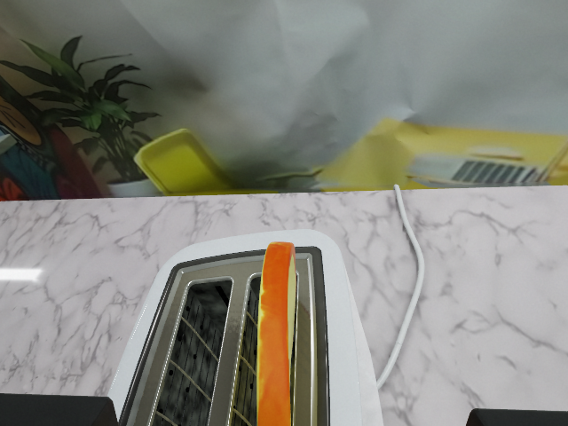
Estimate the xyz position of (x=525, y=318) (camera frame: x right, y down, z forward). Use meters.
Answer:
(0.219, 0.095, 0.360)

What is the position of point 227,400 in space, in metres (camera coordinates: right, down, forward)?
(-0.028, 0.093, 0.197)

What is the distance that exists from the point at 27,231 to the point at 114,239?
190mm

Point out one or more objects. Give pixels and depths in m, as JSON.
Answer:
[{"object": "white power cord", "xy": [398, 343], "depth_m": 0.358}, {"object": "toast slice", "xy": [275, 411], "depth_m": 0.127}]

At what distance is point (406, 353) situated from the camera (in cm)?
36.3

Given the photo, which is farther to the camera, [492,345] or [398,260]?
[398,260]

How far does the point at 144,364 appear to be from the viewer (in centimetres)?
22.3

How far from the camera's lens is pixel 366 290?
42.1 centimetres

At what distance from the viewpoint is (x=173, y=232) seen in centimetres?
56.9

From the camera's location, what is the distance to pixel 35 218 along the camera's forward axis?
686 mm

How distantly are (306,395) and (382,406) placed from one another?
0.180 meters

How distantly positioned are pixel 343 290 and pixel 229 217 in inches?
13.94

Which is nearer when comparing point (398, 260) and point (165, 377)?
point (165, 377)

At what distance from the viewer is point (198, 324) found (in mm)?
276

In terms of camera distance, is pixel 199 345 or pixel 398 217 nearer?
pixel 199 345

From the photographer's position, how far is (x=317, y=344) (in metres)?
0.206

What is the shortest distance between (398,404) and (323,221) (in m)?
0.236

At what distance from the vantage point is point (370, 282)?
0.427 m
